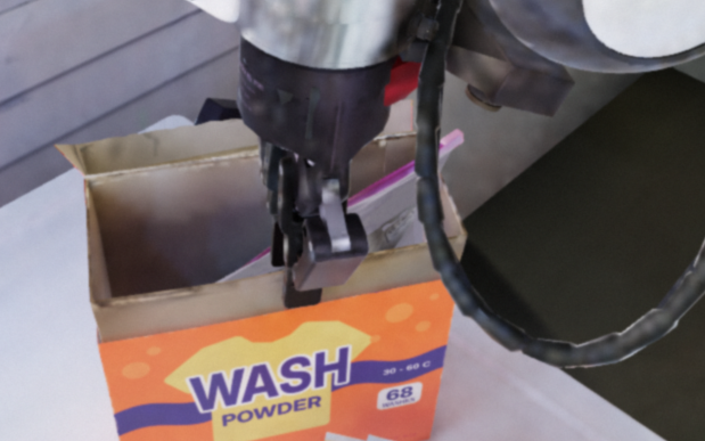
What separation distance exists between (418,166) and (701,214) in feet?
6.744

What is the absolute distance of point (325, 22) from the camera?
14.83 inches

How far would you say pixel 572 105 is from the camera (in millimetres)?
2387

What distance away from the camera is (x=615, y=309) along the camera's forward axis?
2047 millimetres

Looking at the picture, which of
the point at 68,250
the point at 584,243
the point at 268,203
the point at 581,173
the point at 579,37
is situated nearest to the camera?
the point at 579,37

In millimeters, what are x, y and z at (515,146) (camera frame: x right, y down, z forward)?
(385, -175, 2235)

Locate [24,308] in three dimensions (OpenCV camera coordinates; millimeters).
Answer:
(-273, 73, 787)

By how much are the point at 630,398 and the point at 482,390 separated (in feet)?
4.047

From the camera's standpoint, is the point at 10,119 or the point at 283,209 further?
the point at 10,119

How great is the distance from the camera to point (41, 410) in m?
0.716

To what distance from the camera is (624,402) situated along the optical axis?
6.136ft

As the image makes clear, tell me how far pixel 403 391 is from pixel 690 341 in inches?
59.20

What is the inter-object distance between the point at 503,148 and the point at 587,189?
0.281m

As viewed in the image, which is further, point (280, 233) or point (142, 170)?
point (142, 170)

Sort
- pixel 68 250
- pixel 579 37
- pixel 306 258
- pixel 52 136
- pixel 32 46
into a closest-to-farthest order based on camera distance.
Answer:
pixel 579 37, pixel 306 258, pixel 68 250, pixel 32 46, pixel 52 136

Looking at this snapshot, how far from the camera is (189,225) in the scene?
24.79 inches

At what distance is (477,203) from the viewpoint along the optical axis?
7.341 ft

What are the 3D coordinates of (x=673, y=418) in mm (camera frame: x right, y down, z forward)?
(629, 388, 1850)

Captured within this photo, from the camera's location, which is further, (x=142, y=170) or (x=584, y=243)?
(x=584, y=243)

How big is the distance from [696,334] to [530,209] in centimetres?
48.0

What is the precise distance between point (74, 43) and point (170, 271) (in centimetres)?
51.4

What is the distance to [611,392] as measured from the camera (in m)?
1.886

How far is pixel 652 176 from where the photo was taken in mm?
2380
